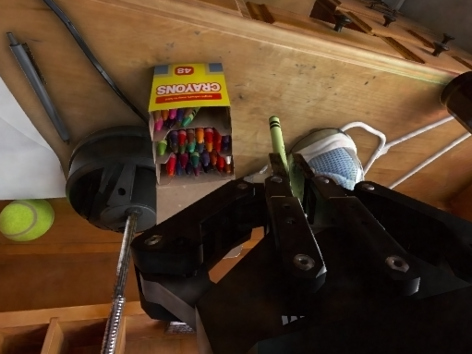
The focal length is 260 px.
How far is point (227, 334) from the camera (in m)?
0.060
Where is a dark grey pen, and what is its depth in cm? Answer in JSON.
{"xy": [34, 79], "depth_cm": 27.2}
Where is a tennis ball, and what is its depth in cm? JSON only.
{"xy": [32, 224], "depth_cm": 36.6}
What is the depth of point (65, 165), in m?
0.370
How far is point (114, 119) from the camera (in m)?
0.331
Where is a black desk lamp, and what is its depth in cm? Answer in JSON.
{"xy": [123, 154], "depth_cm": 30.9}
